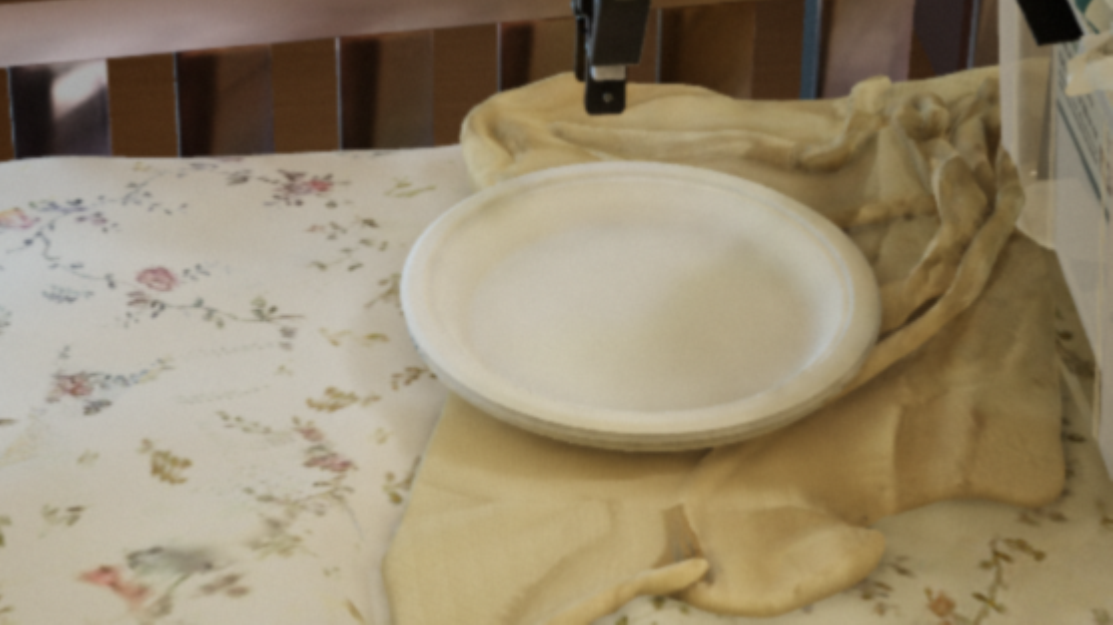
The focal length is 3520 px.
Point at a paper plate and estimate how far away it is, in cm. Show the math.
Location: (512, 274)
Edges: (401, 297), (876, 297)
Apparent span = 876 − 401 = 475 px
Physical span ≈ 25.2 cm
Distance = focal length × physical span ÷ apparent span = 3520 × 25.2 ÷ 475 = 186.7 cm
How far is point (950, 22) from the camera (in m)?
3.705
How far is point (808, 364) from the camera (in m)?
1.837
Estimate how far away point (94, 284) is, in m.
1.935
